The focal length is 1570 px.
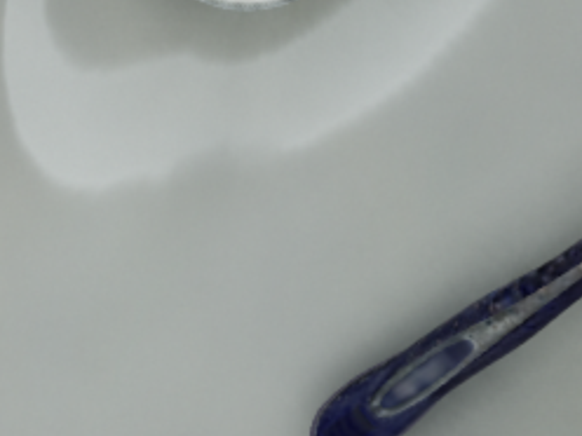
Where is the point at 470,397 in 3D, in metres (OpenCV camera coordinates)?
(0.041, 0.041, 0.362)

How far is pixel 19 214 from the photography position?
37.7 cm

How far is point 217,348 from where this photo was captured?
1.230ft

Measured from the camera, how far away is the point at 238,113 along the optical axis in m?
0.365

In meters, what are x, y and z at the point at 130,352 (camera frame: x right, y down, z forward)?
(-0.039, 0.033, 0.378)

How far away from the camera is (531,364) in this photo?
357 mm

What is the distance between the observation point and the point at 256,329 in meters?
0.372

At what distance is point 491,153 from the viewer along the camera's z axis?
0.352 metres

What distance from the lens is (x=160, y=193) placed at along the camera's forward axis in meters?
0.372

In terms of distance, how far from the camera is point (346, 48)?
35.6 centimetres

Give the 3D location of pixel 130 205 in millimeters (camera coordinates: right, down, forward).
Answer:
(-38, -3, 373)

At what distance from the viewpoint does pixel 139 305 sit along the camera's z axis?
37.7 cm
